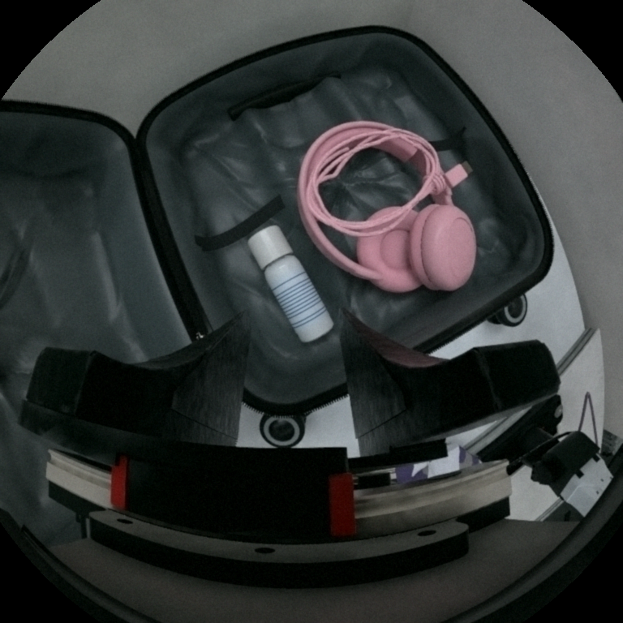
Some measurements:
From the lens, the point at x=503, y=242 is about 0.29 metres away.
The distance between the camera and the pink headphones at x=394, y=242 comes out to 0.25 metres.
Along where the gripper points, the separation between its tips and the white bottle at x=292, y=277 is 0.09 metres.
